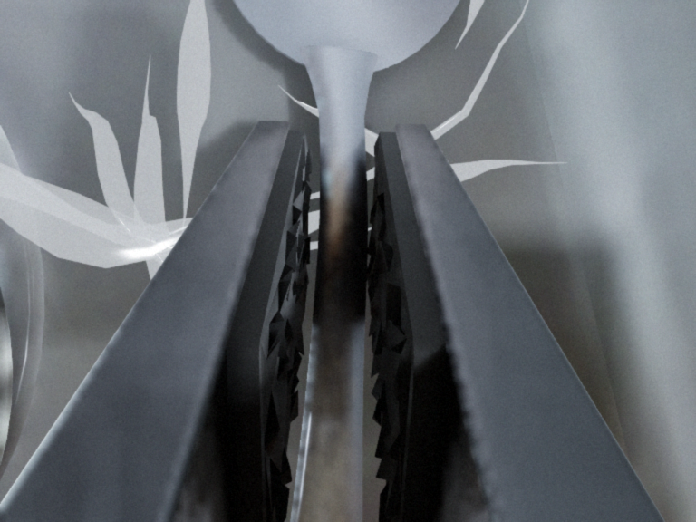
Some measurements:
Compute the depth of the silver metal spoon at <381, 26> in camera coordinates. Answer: 3.9 in
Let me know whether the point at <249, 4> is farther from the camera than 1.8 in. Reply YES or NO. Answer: YES
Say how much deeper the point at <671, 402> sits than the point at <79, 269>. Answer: 0.8 in
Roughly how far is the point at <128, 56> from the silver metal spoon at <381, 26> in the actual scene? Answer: 1.5 in
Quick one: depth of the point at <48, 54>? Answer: 4.0 in
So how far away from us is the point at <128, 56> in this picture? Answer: 4.1 in
